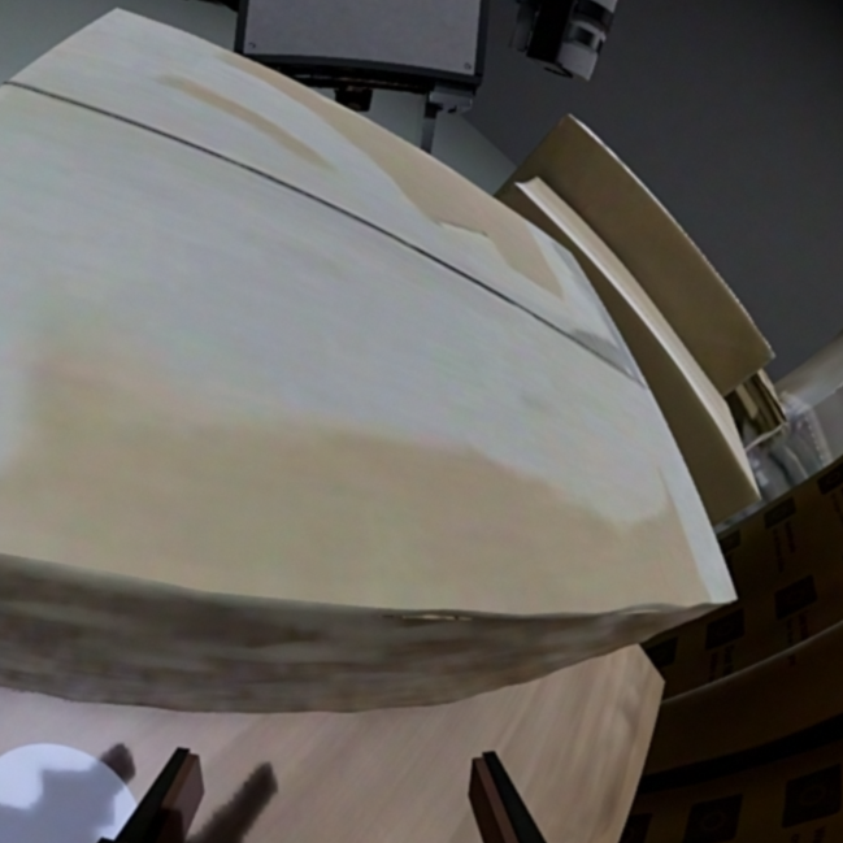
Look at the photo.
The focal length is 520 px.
1. To point the jaws dead-on at the surface at (518, 353), how much should they move horizontally and vertically in the gripper's own frame (cm)? Reply in plain English.
Aiming the tool tip at the surface at (518, 353) without moving forward requires 5.6 cm right and 12.2 cm up.
2. To point the jaws dead-on at the surface at (201, 73), how much should they move horizontally and vertically in the gripper's own frame (cm)? Reply in plain English.
Aiming the tool tip at the surface at (201, 73) without moving forward requires 4.9 cm left and 22.5 cm up.
3. To point the jaws dead-on at the surface at (539, 352), how much should they move horizontally and vertically in the gripper's own frame (cm)? Reply in plain English.
Aiming the tool tip at the surface at (539, 352) without moving forward requires 6.8 cm right and 12.4 cm up.
4. Along the approach axis only, how far from the fingertips to the surface at (518, 353) (cm)? Reply in plain English.
Along where the gripper points, the separation between its tips and the surface at (518, 353) is 3.2 cm.
5. Still short of the surface at (539, 352) after the jaws advance 9 cm straight ahead? Reply YES or NO.
NO
6. Is the surface at (201, 73) beyond where the jaws end up after a 4 cm advance along their pointing direction? Reply YES or NO.
NO
